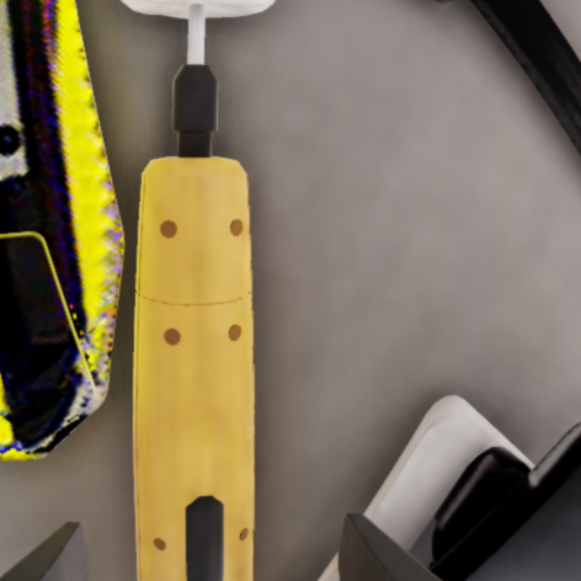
How much distance lies between the surface at 207,380 and the surface at 43,276, point to point? I need it in cm. Answer in a sentence. The Euclidean distance from the surface at 207,380 to the surface at 43,276 measures 3.6 centimetres.
Which sits in front relative to the camera, the surface at 428,414 or the surface at 43,276? Answer in a sentence. Between the surface at 428,414 and the surface at 43,276, the one that comes first in depth is the surface at 43,276.
How far away does the surface at 495,542 sit from the point where this was shot? I need it in cm. Answer in a sentence. Along the camera's viewing axis, the surface at 495,542 is 12.0 centimetres out.
Is the surface at 207,380 nearer than 5 centimetres to the camera or not? No.
Checking: how far is the surface at 495,542 from the surface at 428,414? I need it in cm. Answer in a sentence. distance from the surface at 495,542 to the surface at 428,414 is roughly 3.8 centimetres
For the log: distance between the surface at 177,561 and the surface at 17,249? I need it in cm. Answer in a sentence. The surface at 17,249 lies at a distance from the surface at 177,561 of about 7.2 centimetres.
